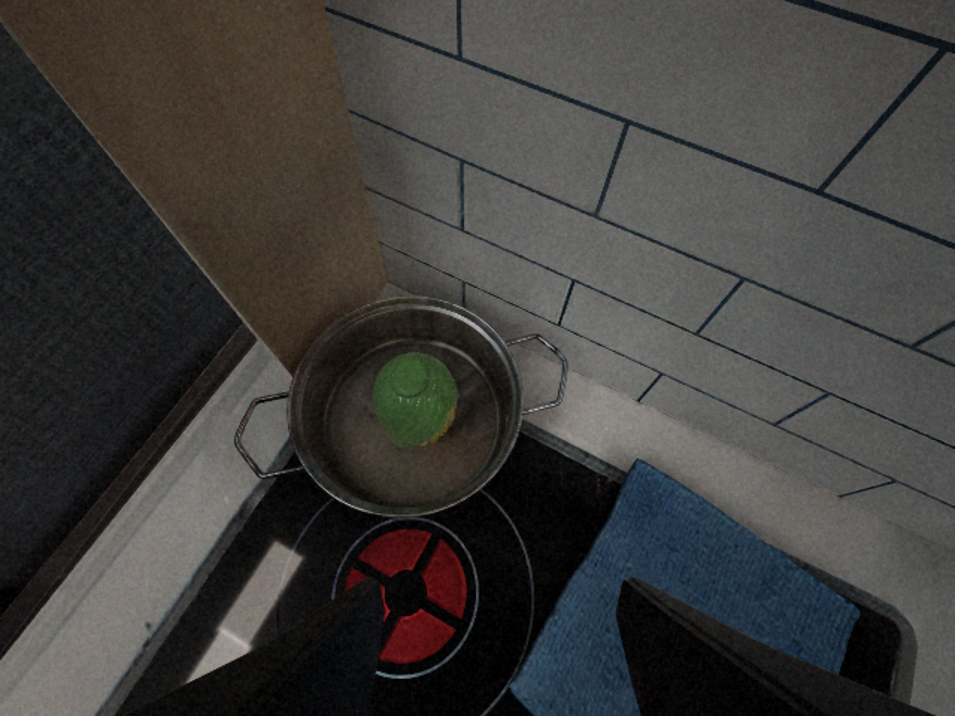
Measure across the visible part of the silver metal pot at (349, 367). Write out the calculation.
True span ≈ 10.0 cm
Edges: (325, 329), (483, 487)
Span in pixels = √((483 − 325)² + (487 − 329)²) = 223 px
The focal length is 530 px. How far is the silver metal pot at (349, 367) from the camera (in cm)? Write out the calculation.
Distance = focal length × true span ÷ span in pixels = 530 × 10.0 ÷ 223 = 23.8 cm
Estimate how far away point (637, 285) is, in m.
0.19
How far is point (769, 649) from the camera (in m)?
0.06
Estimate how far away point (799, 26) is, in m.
0.10
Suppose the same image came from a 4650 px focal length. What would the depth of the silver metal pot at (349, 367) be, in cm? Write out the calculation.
Distance = focal length × true span ÷ span in pixels = 4650 × 10.0 ÷ 223 = 208.5 cm
